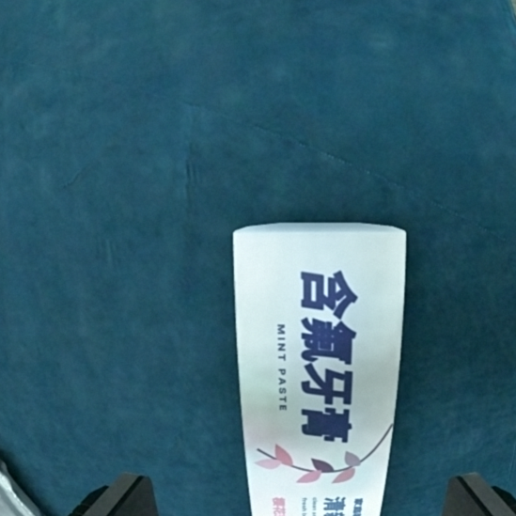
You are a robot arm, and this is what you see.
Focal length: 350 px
- Compute the x-y correction (gripper frame, no approach) needed to point the gripper at the toothpaste box at (327, 376). [centimeters] Answer in a sentence.
- To center the toothpaste box at (327, 376) on the tool axis, the gripper moves 0.9 centimetres to the right and 2.9 centimetres up.
- Looking at the gripper, is point (478, 177) off to its left or its right? Answer in a sentence.
- To line up with point (478, 177), the gripper must shift right.
- Robot, how far forward along the gripper's pointing direction is the toothpaste box at (327, 376) from your fingertips (centimeters)? Answer in a sentence.
- Moving straight along its axis, the tool tip reaches the level of the toothpaste box at (327, 376) after 3.3 centimetres.
